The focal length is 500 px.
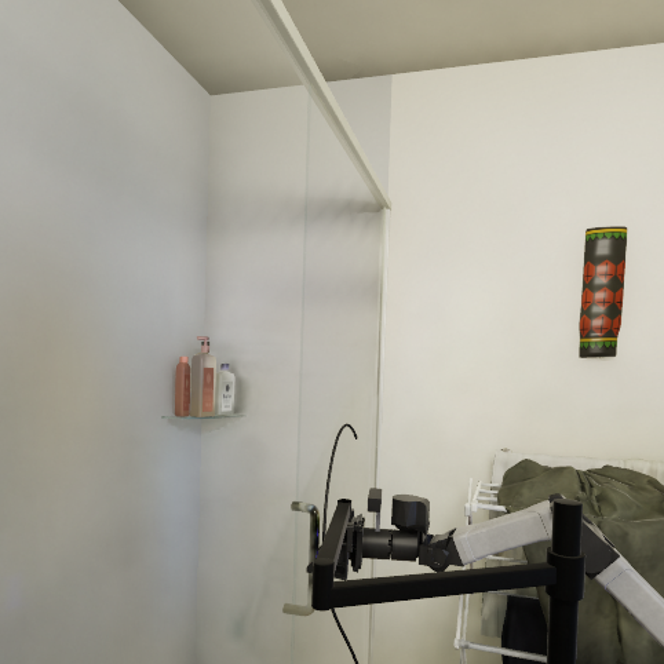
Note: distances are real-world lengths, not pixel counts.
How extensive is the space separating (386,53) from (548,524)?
1.582 metres

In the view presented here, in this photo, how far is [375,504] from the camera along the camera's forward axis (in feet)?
2.902

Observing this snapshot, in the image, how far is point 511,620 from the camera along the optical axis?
1.419 metres

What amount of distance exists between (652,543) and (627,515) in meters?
0.095

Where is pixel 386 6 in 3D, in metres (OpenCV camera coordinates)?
(0.170, -0.919, 1.568)

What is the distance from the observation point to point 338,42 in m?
1.739

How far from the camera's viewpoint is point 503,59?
1.757 meters

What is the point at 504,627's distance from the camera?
141.9cm

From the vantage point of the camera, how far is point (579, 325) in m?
1.578

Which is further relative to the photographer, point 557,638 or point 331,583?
point 557,638

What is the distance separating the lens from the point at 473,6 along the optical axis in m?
1.537

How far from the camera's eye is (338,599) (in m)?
0.474

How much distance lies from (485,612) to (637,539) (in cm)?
66.0

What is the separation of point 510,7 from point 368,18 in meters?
0.412

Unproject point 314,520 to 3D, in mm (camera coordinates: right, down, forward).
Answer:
(-29, 370, 928)

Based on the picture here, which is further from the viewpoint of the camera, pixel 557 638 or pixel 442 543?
pixel 442 543
